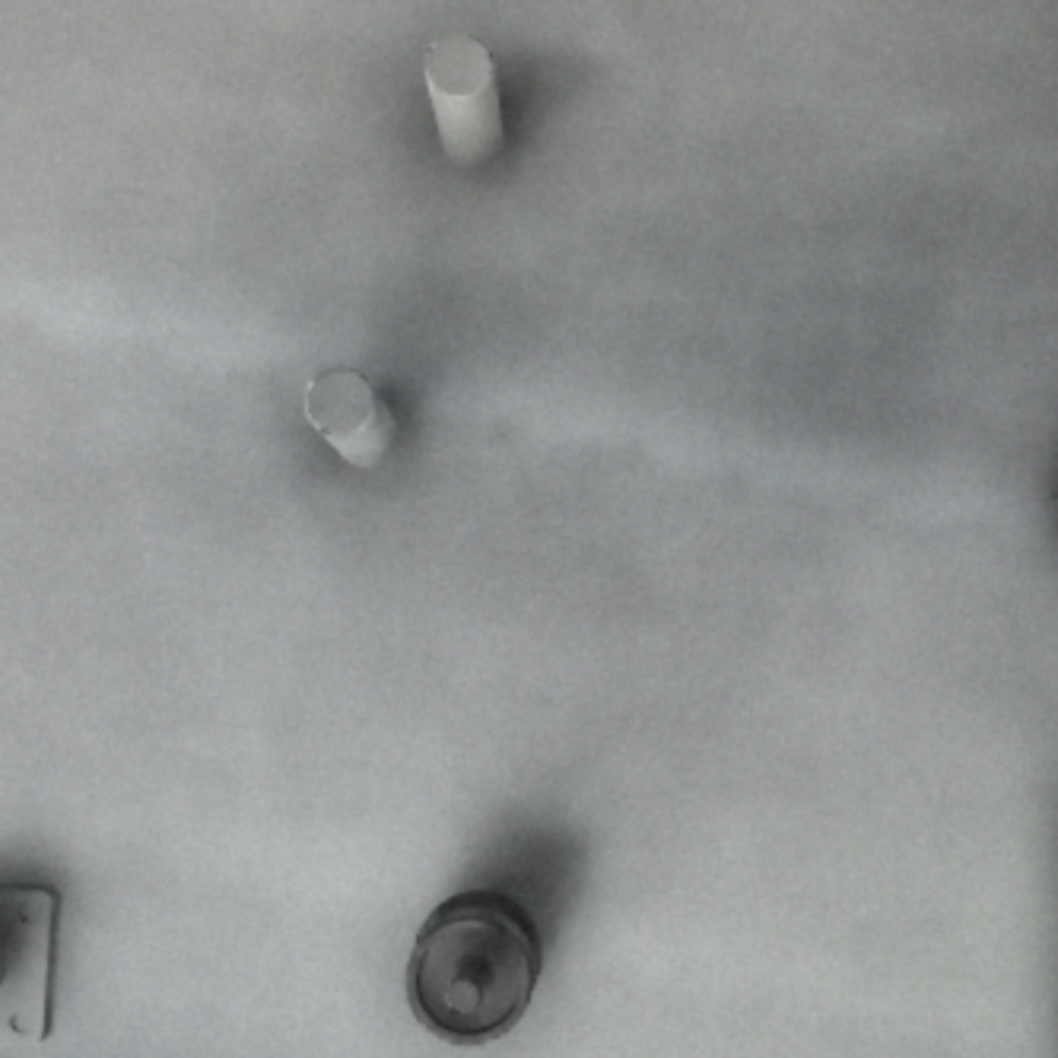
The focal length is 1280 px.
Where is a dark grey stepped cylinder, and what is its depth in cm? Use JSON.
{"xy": [452, 992], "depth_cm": 12.9}
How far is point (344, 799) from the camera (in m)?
0.152
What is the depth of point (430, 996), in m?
0.138
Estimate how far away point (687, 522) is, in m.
0.156
